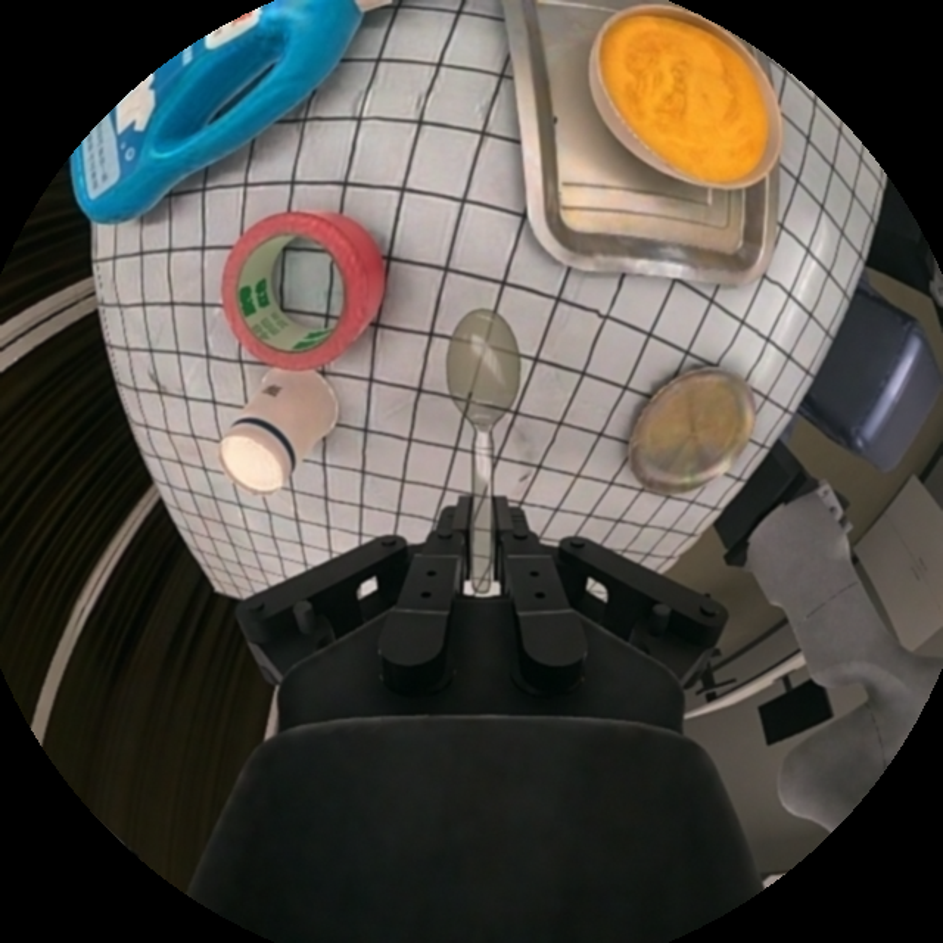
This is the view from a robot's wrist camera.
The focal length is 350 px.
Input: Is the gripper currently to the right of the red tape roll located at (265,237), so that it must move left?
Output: yes
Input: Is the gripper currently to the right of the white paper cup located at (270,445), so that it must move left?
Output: yes
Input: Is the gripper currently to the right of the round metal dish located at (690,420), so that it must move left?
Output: no
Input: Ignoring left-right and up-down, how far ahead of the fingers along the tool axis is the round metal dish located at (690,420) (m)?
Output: 0.130
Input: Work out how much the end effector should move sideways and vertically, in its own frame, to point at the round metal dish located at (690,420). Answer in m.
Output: right: 0.182 and up: 0.031
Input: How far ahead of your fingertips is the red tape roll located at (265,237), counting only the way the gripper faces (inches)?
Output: 1.2
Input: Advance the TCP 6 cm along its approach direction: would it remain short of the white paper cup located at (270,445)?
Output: no
